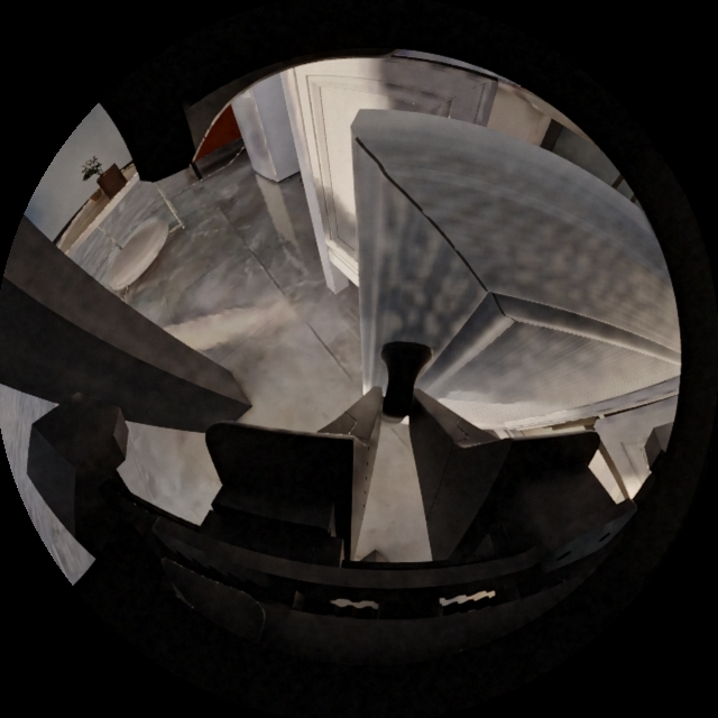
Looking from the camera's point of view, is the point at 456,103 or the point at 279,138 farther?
the point at 279,138

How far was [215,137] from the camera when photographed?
37.82 inches

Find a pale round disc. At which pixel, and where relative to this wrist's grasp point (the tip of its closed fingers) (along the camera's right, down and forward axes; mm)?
(145, 247), offset (-1104, -587, 753)

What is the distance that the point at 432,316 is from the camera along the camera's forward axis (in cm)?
6.3

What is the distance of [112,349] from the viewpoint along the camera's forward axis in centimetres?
21.7

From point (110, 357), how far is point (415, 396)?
37.5 cm

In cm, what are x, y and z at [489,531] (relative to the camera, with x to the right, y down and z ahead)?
(2.9, 3.8, 4.1)

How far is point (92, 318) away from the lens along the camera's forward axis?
0.189m

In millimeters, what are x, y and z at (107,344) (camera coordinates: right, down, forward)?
(-321, -18, 206)

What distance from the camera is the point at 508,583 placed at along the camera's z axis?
0.99 inches

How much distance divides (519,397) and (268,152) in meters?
1.321

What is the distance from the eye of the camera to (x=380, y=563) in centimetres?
3.7

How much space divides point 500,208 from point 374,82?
29.2cm

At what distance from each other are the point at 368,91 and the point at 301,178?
546mm

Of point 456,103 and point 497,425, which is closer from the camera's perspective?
point 456,103

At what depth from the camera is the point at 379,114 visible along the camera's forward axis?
2.6 centimetres

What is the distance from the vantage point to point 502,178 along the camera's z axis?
0.025 m

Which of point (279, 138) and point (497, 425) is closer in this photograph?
point (497, 425)
